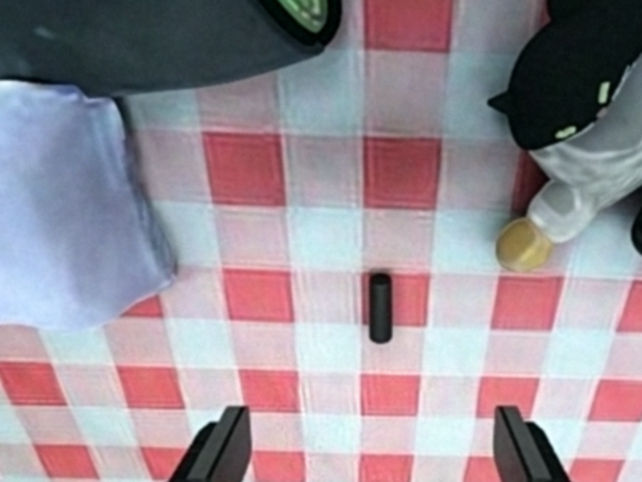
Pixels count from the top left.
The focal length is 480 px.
Operator: How far would my fingertips travel in a straight line to get to the black cylinder at (x=383, y=280)? No need to be exact. Don't use digits.
Robot: Eleven centimetres.
Operator: Relative to my fingertips, how far to the side is the light purple package at (x=17, y=188)? No need to be exact. Don't use digits.
Robot: Left by fifteen centimetres.
Operator: What's the approach distance from the fingertips to the light purple package at (x=17, y=188)? No need to be exact. Don't use digits.
Robot: Five centimetres.
Operator: In gripper coordinates, how is pixel (x=511, y=11) offset from the fingertips? No need to be exact. Don't use digits.
Robot: Right by six centimetres; up by fifteen centimetres; forward by eight centimetres.
